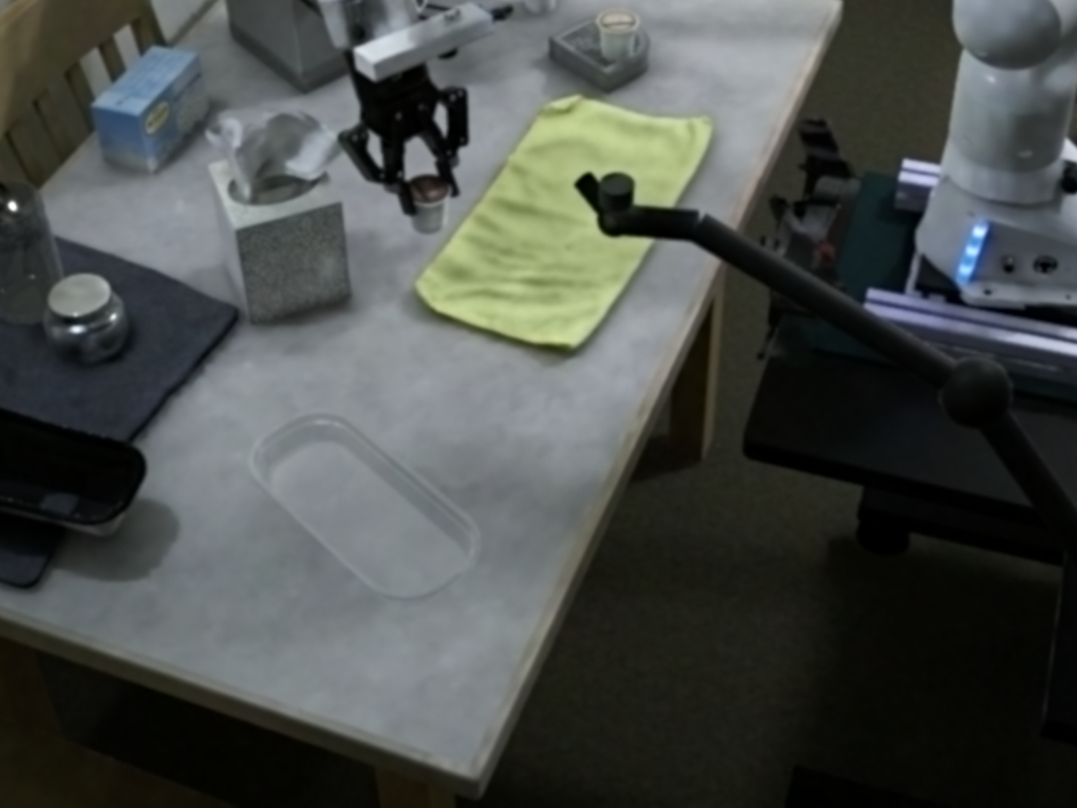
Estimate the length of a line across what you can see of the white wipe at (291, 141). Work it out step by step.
True span ≈ 10.7 cm
Edges: (227, 162), (329, 129)
Apparent span = √((329 − 227)² + (162 − 129)²) = 107 px
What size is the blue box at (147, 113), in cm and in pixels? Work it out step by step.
True span ≈ 15.6 cm
Edges: (102, 156), (200, 63)
Apparent span = √((200 − 102)² + (156 − 63)²) = 135 px
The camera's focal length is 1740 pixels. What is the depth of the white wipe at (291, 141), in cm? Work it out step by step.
Distance from the camera = focal length × true span ÷ apparent span = 1740 × 10.7 ÷ 107 = 174.0 cm
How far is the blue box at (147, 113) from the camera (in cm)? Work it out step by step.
Distance from the camera = focal length × true span ÷ apparent span = 1740 × 15.6 ÷ 135 = 201.1 cm
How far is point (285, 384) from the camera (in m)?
1.728
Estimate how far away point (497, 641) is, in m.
1.492
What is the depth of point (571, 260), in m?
1.837
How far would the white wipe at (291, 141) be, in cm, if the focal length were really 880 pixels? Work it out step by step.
Distance from the camera = focal length × true span ÷ apparent span = 880 × 10.7 ÷ 107 = 88.0 cm
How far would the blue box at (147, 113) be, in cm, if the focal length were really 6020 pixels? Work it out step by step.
Distance from the camera = focal length × true span ÷ apparent span = 6020 × 15.6 ÷ 135 = 695.6 cm
